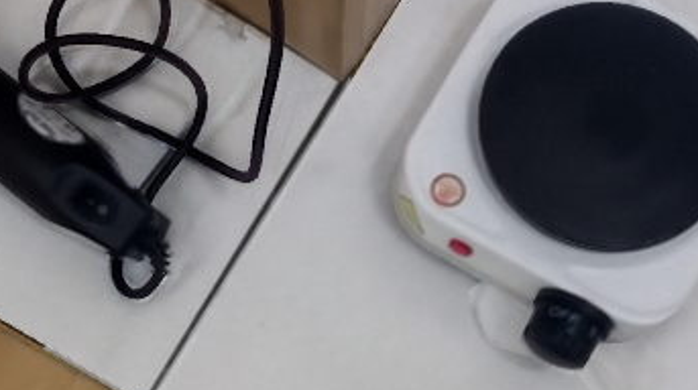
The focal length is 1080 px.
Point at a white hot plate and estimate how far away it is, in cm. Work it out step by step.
Position in the image: (574, 236)
Opposite edges: (493, 344), (672, 10)
Size in the image = √((672 − 493)² + (344 − 10)²) = 379 px
True size ≈ 15.9 cm
Distance from the camera = focal length × true size / size in the image = 1080 × 15.9 / 379 = 45.3 cm
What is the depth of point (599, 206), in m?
0.428
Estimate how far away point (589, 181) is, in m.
0.431
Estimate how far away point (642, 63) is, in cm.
44.2
